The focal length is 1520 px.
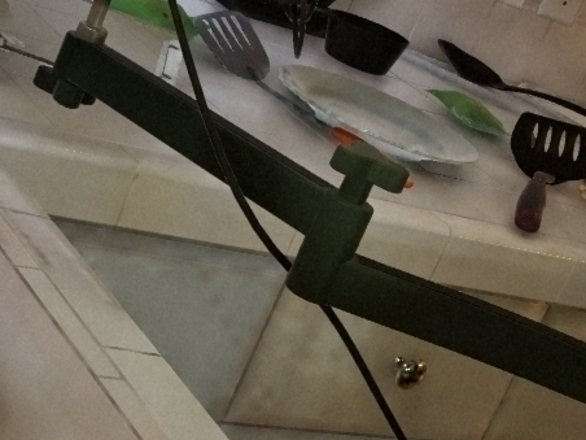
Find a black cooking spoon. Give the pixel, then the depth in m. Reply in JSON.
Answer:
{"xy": [476, 69], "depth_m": 2.006}

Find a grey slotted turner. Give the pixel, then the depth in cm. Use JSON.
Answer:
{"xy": [256, 65], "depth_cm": 148.2}

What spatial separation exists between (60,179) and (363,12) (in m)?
0.943

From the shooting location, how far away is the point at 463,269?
1.295 meters

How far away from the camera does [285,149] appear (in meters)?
1.283

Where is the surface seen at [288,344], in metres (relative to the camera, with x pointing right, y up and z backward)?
(-0.004, -0.102, -1.248)

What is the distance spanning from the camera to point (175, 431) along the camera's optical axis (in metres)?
0.719

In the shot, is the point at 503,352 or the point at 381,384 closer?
the point at 503,352

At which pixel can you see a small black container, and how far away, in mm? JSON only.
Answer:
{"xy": [377, 56], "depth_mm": 1736}

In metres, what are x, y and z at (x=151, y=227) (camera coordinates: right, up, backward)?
(-0.103, -0.006, -1.104)

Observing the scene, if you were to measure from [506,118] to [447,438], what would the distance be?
565 mm

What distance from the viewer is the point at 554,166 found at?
1.600 m

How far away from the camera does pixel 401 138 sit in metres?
1.471

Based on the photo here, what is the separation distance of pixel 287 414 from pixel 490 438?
0.833 ft

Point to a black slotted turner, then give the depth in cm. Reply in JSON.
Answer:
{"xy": [539, 168], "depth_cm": 159.4}

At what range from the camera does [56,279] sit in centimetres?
82.6

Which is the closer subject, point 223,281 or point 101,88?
point 101,88

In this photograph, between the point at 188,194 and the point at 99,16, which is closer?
the point at 99,16

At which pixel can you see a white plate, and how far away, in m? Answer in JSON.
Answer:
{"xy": [423, 139], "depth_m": 1.499}

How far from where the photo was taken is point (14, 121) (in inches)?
41.39

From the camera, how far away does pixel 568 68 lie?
7.069 feet

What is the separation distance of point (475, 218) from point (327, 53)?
0.486 m
